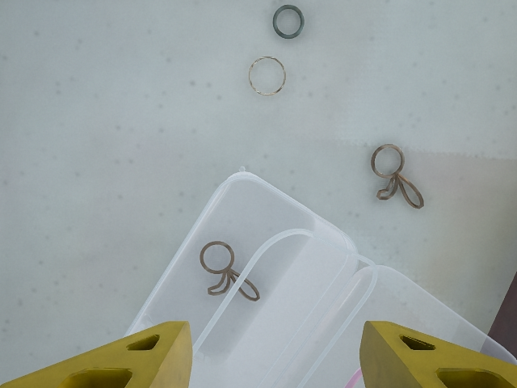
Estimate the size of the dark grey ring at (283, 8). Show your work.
True size ≈ 1.7 cm
Opposite edges: (277, 33), (300, 10)
Size in the image = √((300 - 277)² + (33 - 10)²) = 33 px
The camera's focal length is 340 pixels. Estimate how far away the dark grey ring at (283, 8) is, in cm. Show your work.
Distance from the camera = focal length · true size / size in the image = 340 · 1.7 / 33 = 17.5 cm
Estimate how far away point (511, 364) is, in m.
0.06
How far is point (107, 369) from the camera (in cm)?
6.1
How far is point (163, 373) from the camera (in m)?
0.06
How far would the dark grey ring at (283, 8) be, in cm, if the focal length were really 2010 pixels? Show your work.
Distance from the camera = focal length · true size / size in the image = 2010 · 1.7 / 33 = 103.5 cm
